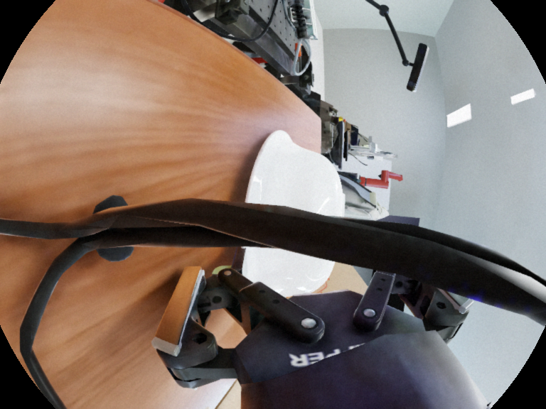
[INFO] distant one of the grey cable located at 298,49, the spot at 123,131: grey cable located at 298,49
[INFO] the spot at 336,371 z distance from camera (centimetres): 3.2
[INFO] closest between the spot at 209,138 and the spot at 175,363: spot at 175,363
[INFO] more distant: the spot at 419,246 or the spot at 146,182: spot at 146,182
